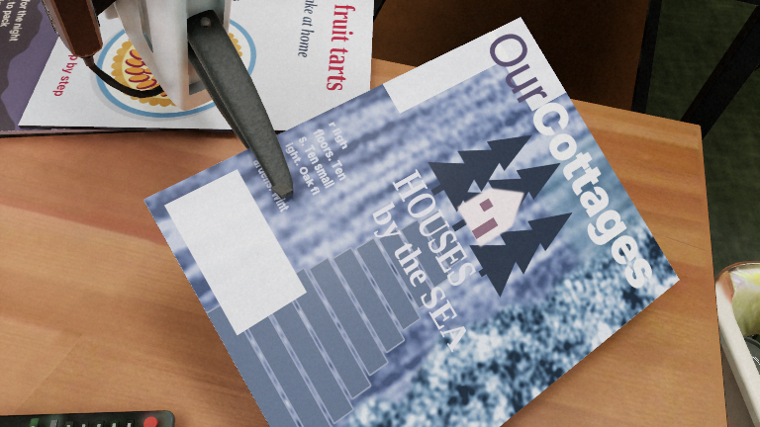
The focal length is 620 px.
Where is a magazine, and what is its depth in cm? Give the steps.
Location: (467, 171)
Opposite edges: (336, 105), (510, 417)
Apparent size = √((510 − 336)² + (417 − 105)²) = 357 px
Real size ≈ 21.5 cm
Distance from the camera = focal length × real size ÷ apparent size = 620 × 21.5 ÷ 357 = 37.3 cm
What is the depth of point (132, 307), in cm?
43.2
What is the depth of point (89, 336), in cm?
41.9
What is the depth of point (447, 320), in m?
0.370
